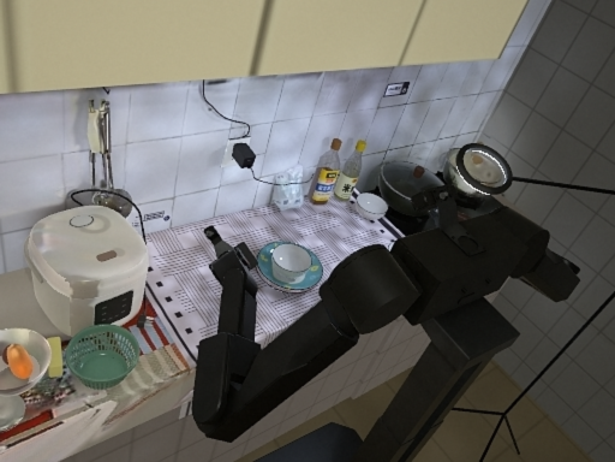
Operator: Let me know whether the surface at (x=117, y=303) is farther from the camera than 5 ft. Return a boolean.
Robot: false
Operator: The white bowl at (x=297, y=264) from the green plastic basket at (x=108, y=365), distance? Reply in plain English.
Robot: Going straight from the white bowl at (x=297, y=264) to the green plastic basket at (x=108, y=365) covers 2.0 ft.
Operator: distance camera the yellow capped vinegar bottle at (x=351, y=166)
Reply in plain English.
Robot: As far as I can tell, the yellow capped vinegar bottle at (x=351, y=166) is 6.2 ft from the camera.
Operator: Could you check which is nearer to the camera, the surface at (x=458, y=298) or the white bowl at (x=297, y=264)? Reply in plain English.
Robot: Of the surface at (x=458, y=298) and the white bowl at (x=297, y=264), the camera is closer to the surface at (x=458, y=298).
